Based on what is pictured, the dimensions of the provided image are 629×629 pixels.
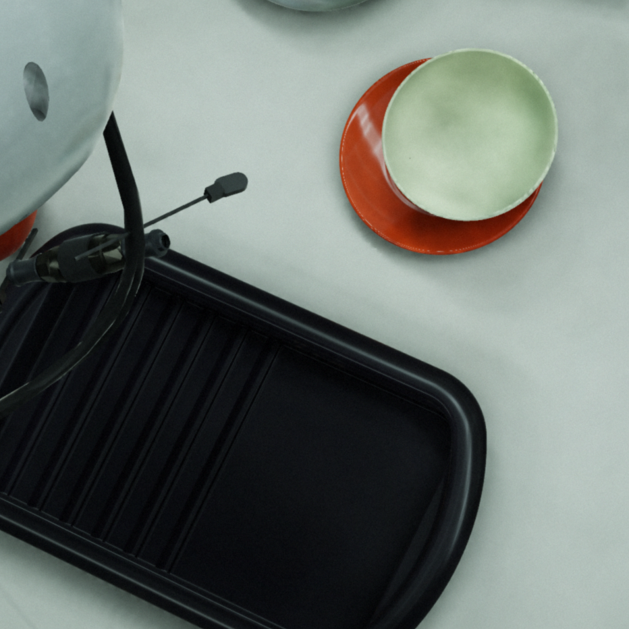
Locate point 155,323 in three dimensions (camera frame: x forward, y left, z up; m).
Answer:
(1.263, 0.077, -0.004)

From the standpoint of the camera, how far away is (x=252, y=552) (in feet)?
4.02

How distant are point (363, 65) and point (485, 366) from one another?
6.40 inches

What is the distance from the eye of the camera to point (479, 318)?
1234 millimetres

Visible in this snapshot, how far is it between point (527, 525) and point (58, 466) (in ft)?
0.74

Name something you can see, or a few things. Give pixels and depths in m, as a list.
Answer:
- pale green bowl (439, 134): 1.246 m

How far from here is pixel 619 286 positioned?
122.5 cm

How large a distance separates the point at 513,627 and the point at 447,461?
3.23 inches

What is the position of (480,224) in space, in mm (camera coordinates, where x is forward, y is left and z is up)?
(1236, -78, 42)

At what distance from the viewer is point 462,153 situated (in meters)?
1.25

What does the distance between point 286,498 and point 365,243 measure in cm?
12.8

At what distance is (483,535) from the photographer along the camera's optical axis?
1.21 meters

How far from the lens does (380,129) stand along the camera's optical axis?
1259mm

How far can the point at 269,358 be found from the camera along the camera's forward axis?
124.6 cm

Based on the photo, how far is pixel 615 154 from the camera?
4.068 feet
